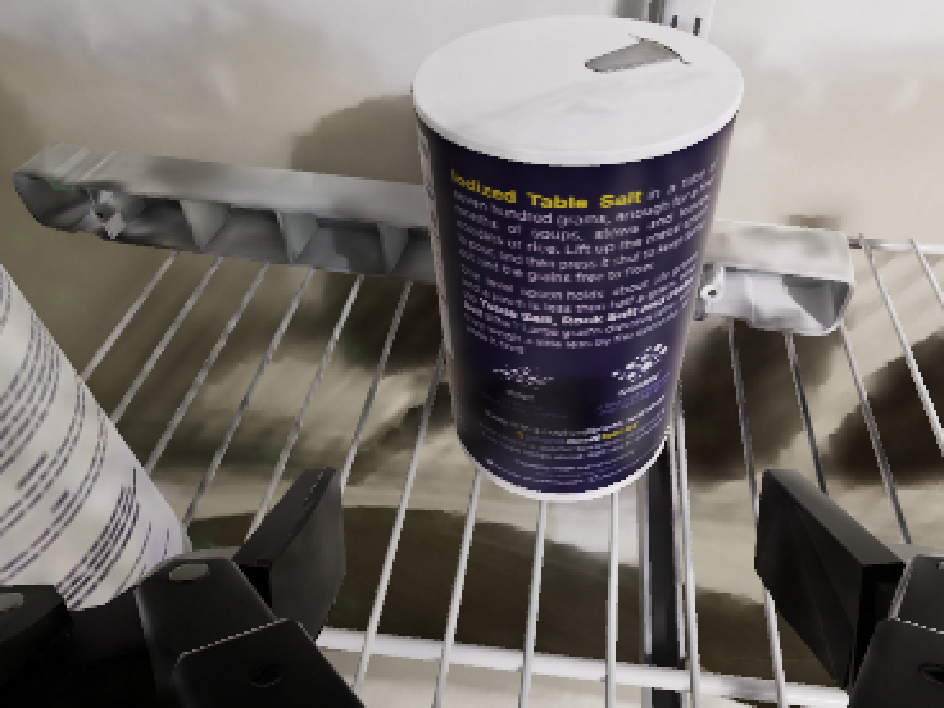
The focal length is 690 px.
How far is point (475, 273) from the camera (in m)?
0.18
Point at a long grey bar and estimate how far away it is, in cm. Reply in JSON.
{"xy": [360, 242], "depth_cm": 35.7}
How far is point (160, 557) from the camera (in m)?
0.20
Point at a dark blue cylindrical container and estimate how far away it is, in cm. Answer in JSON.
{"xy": [534, 332], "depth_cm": 18.9}
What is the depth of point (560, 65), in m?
0.18
